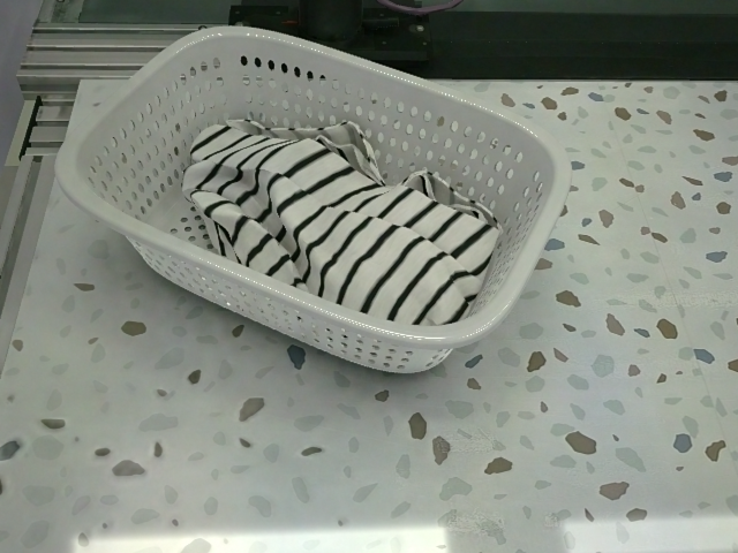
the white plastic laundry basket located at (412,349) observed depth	55.4 cm
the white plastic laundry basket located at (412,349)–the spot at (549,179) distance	16.6 cm
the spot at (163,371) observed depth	60.5 cm
